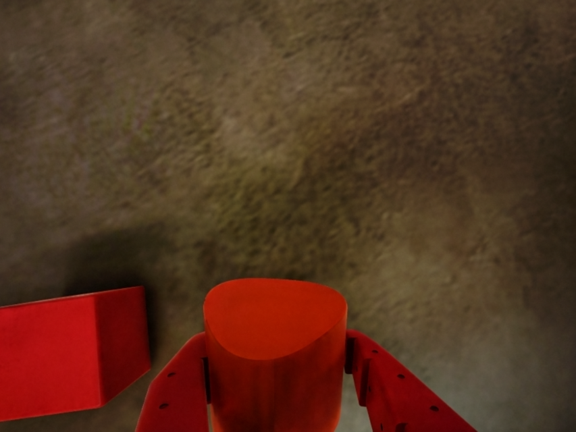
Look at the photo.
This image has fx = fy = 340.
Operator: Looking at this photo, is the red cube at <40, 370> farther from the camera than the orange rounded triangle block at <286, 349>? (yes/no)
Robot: Yes
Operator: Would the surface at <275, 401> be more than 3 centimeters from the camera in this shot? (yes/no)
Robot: Yes
